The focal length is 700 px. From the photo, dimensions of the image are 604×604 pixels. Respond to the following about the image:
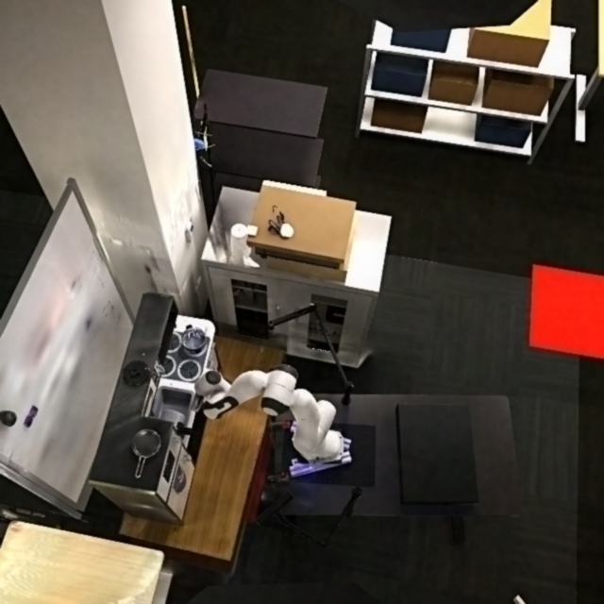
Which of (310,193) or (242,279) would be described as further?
(242,279)

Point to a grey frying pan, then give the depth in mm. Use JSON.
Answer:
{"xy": [148, 439], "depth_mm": 2995}

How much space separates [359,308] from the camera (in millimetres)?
3713

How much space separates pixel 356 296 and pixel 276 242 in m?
0.558

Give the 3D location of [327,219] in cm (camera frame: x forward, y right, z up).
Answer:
(336.5, 12.4, 39.5)

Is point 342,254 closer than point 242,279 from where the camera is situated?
Yes

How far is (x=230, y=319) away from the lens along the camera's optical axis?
418.1 centimetres

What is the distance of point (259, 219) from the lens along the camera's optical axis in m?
3.355

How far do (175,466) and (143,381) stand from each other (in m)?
0.439

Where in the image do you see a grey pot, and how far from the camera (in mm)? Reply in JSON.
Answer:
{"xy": [198, 341], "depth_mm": 3589}

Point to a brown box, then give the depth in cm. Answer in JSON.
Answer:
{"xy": [323, 239], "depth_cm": 331.6}

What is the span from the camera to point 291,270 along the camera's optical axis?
11.548 feet

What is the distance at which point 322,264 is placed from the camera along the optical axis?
11.157ft

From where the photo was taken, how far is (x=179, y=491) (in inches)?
133.80

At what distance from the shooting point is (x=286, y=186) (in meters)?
3.615

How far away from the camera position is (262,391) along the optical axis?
2.889 meters

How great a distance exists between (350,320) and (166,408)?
109.7 centimetres

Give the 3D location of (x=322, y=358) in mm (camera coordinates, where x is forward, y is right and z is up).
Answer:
(4452, 129, -356)

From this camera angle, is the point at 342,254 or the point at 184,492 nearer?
the point at 342,254

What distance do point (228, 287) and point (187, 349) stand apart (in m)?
0.453
